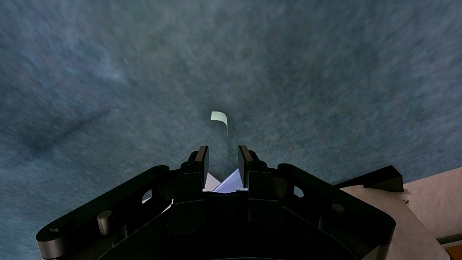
Looking at the image, is the spot at 397,209 situated on the gripper's left or right?
(A) right (B) left
(A)
Say how far the tool tip is from the light teal strip.
(A) 2.6 inches (B) 1.8 inches (C) 1.3 inches (D) 3.7 inches
(B)
In gripper terms, how much left/right and up/down until the tool tip points at the spot at 236,183?
(A) right: 0.6 inches / down: 2.1 inches (B) right: 0.6 inches / up: 2.1 inches
(A)
Move the end effector until it points at the spot at 395,181 — how far in each direction, sideways and vertical?
(A) right: 9.3 inches / down: 2.5 inches (B) left: 9.3 inches / down: 2.5 inches (C) left: 9.3 inches / up: 2.5 inches (D) right: 9.3 inches / up: 2.5 inches
(A)
What's the camera depth reading for the spot at 395,181?
(A) 15.5 inches (B) 9.0 inches
(B)
How far ahead of the fingertips is the spot at 397,209, measured along the gripper's pointing direction?
(A) 0.9 inches (B) 3.4 inches (C) 2.2 inches (D) 1.4 inches
(D)
